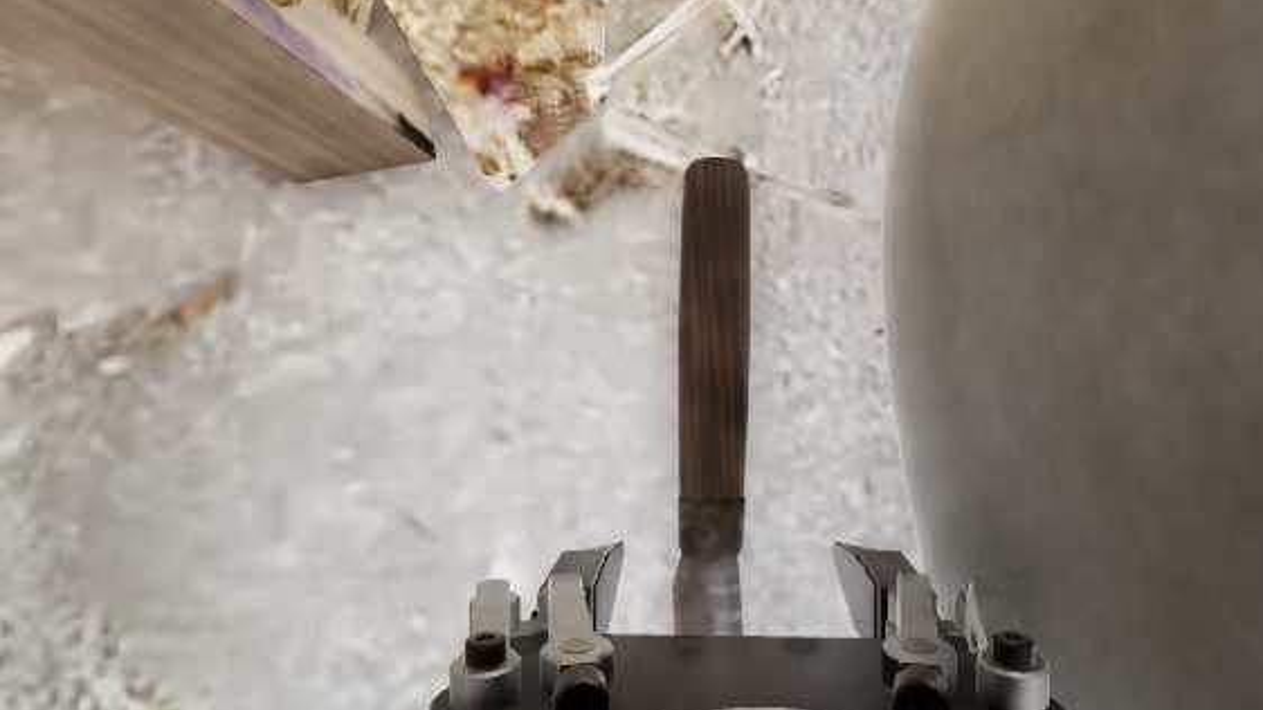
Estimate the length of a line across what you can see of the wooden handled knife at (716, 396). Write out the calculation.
True size ≈ 2.4 cm
Endpoints: (679, 396), (748, 397)
Size in the image = sqrt((748 - 679)^2 + (397 - 396)^2) = 69 px
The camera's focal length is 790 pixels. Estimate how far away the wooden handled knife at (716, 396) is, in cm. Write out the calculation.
Depth = focal length * true size / size in the image = 790 * 2.4 / 69 = 27.5 cm
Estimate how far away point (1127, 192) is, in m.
0.13
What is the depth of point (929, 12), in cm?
22.1
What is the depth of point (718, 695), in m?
0.12
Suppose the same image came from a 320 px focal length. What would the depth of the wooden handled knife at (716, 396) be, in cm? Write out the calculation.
Depth = focal length * true size / size in the image = 320 * 2.4 / 69 = 11.1 cm
